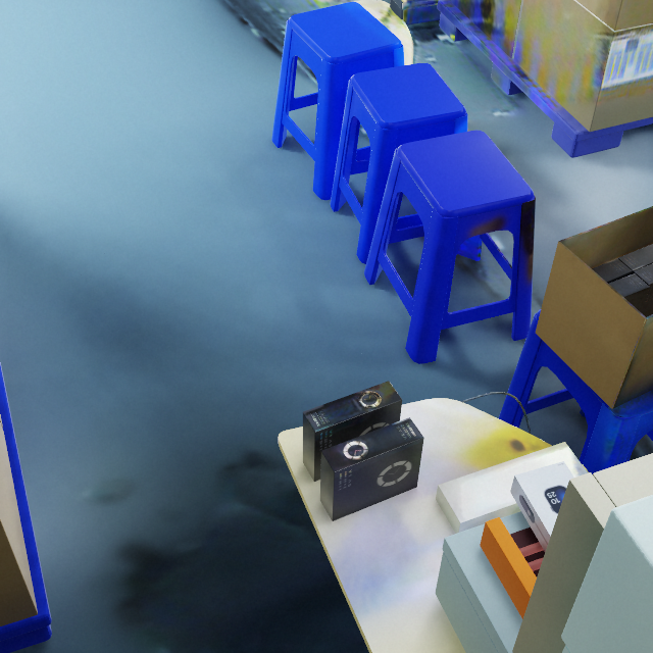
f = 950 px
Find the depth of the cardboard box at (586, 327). 5.8ft
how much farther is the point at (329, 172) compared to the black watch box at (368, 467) 5.0ft
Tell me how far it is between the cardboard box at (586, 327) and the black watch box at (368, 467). 1.9ft
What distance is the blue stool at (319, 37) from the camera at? 9.3ft
